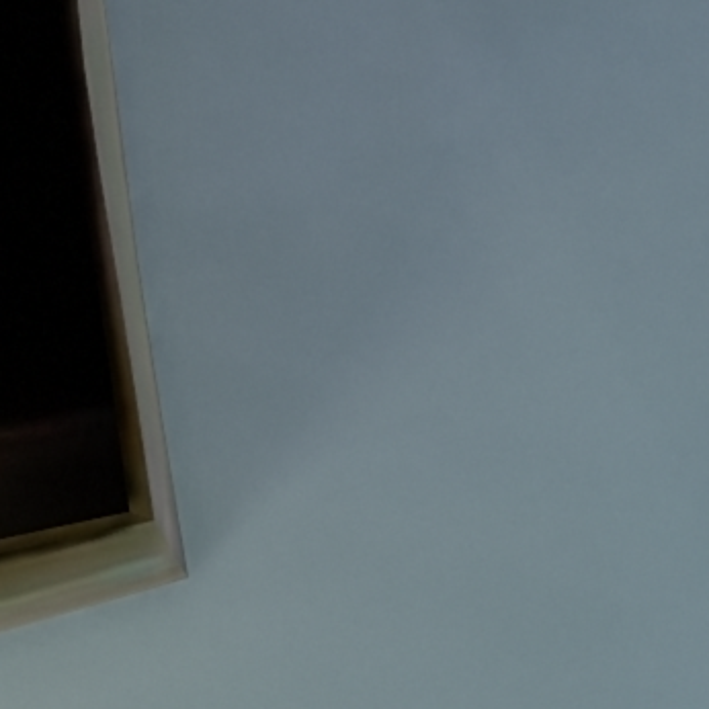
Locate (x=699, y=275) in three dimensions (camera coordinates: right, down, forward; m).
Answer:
(0.103, -0.024, 0.487)

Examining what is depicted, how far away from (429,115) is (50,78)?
0.119 meters

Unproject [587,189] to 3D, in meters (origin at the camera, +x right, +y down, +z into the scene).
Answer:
(0.071, -0.051, 0.496)

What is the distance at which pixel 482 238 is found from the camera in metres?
0.487

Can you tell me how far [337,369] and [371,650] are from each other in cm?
8.3

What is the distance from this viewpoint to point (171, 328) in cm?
46.9

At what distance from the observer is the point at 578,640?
44.3 cm

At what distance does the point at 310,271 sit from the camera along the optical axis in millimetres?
479

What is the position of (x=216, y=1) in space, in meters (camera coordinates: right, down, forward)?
(-0.045, -0.114, 0.513)

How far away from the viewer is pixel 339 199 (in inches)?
19.25

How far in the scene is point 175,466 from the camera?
17.87 inches

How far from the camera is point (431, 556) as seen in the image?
0.449 meters

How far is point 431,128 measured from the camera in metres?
0.500

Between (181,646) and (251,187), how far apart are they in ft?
0.469

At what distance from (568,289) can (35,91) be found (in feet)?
0.567

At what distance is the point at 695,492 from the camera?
18.16 inches
